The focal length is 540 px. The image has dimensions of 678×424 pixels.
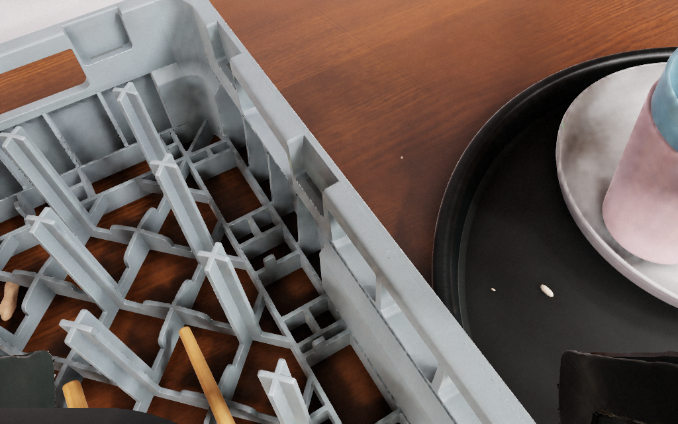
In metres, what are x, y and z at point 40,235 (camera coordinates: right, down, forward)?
(-0.121, 0.009, 0.217)

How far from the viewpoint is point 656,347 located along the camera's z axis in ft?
0.890

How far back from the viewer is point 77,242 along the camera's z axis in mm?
241

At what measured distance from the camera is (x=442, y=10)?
43.4cm

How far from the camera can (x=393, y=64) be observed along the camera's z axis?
40.0 centimetres

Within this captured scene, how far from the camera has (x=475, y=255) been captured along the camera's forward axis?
304mm

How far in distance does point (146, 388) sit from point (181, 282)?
0.068 meters

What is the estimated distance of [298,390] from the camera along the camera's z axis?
0.186 metres

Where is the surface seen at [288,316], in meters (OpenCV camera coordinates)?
(-0.026, 0.053, 0.271)

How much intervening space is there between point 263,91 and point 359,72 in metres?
0.167

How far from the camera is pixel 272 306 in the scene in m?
0.274

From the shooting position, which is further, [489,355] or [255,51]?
[255,51]

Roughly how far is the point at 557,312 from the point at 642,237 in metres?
0.058

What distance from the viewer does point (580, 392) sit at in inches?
3.50

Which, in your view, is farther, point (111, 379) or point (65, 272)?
point (65, 272)

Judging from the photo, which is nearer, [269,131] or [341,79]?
[269,131]

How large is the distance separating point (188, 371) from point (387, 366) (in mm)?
108
